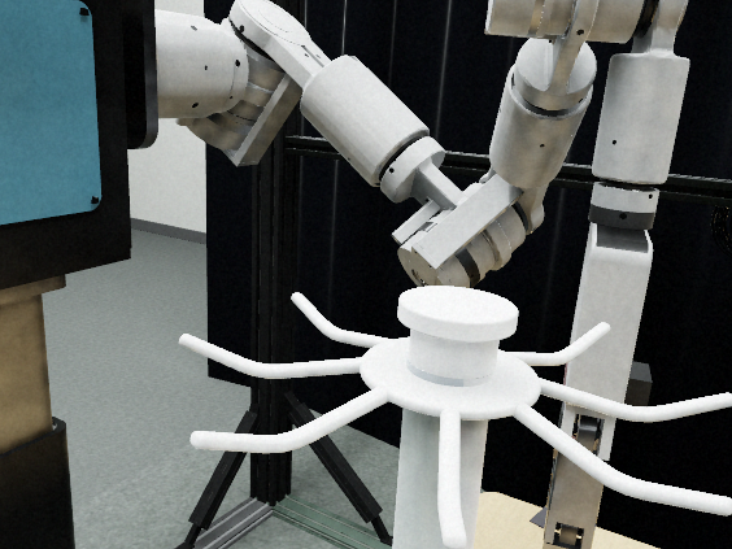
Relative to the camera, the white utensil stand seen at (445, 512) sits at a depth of 10.3 centimetres.
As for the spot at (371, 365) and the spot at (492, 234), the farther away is the spot at (492, 234).
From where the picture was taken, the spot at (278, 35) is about 80.2 centimetres away.
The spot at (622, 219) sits 50.3 centimetres from the camera.
